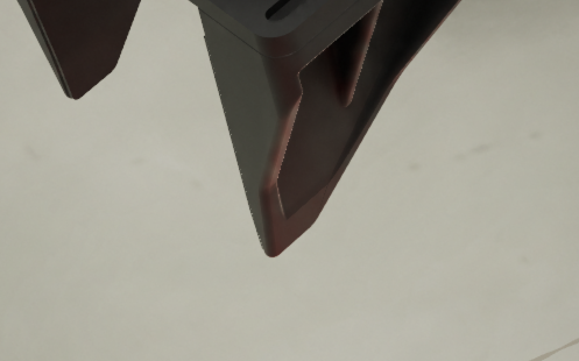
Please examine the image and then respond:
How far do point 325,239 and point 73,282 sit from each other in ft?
0.31

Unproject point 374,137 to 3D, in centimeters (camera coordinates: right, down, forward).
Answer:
(3.2, -1.6, 93.3)

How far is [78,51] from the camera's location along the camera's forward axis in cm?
50.0

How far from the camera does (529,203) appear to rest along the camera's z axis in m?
0.91

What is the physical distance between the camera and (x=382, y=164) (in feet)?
3.03

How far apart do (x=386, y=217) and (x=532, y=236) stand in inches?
2.13

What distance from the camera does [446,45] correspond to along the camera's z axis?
3.187ft

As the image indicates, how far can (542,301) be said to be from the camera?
87.9cm

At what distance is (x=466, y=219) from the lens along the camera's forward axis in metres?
0.91

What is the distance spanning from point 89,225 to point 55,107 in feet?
0.21

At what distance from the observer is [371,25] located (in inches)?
16.68

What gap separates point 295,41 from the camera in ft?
1.31

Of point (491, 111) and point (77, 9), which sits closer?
point (77, 9)

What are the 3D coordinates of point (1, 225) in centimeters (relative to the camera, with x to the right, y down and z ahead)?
(-10.4, 1.6, 89.1)

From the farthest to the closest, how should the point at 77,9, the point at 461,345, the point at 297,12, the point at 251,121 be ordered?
1. the point at 461,345
2. the point at 77,9
3. the point at 251,121
4. the point at 297,12

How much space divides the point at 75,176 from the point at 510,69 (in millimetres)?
179

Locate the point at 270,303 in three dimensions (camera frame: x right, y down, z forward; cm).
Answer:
(-0.7, 4.3, 87.1)

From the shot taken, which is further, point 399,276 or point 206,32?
point 399,276

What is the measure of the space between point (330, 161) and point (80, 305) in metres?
0.41

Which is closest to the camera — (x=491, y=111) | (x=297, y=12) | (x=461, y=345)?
(x=297, y=12)

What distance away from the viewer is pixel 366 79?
1.506 feet

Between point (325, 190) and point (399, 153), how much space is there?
0.46 m

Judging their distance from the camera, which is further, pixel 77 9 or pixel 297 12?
pixel 77 9
